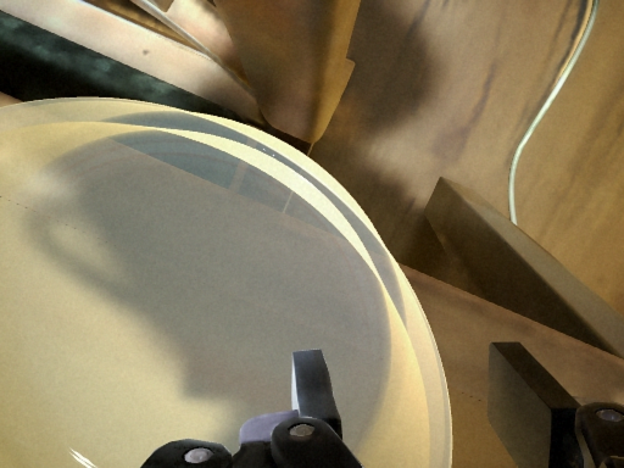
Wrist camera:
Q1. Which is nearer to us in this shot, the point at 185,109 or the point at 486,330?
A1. The point at 486,330.

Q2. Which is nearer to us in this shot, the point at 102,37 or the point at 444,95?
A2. The point at 102,37.

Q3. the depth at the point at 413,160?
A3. 38.5 inches.

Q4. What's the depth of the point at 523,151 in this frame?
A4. 38.0 inches.

